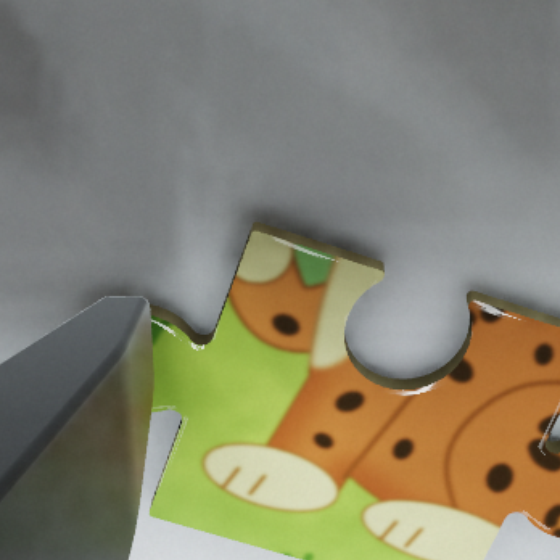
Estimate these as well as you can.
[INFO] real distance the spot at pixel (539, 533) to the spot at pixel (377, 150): 5 centimeters.
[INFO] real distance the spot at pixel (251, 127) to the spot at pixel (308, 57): 1 centimeter.
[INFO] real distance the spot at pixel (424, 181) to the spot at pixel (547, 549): 5 centimeters.
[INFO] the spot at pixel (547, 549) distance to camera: 15 centimeters.
